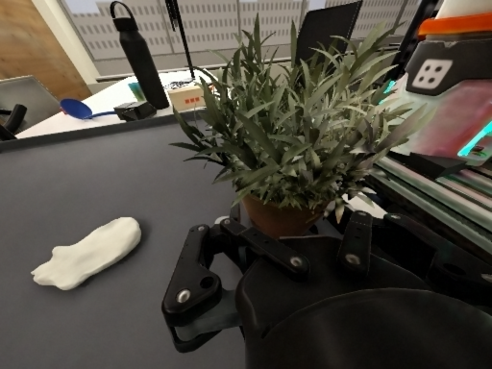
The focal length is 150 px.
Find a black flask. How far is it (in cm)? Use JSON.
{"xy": [151, 85], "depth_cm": 52.7}
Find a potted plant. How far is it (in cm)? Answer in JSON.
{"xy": [303, 167], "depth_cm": 7.0}
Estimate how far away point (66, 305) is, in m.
0.13
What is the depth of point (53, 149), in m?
0.36
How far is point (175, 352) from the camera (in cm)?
10.5
